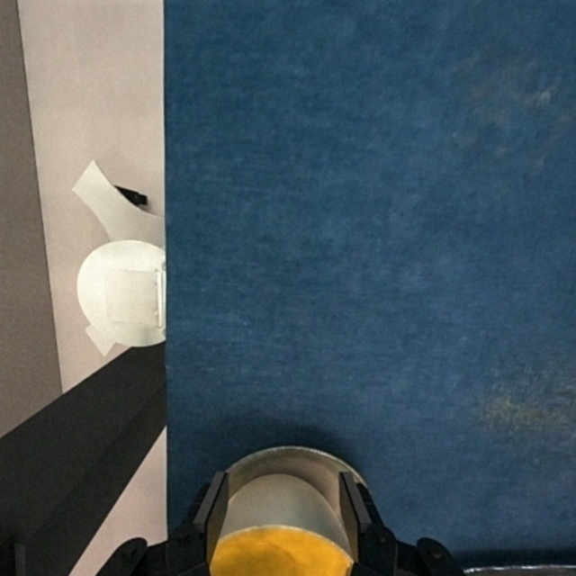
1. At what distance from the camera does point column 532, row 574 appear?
0.216 meters.
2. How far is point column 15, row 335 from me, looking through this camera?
0.955 meters.
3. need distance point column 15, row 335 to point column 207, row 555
1.356 meters.
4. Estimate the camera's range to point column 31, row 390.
1.007 meters.
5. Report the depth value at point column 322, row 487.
0.217 meters.
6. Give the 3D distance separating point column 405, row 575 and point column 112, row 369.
0.599 meters.
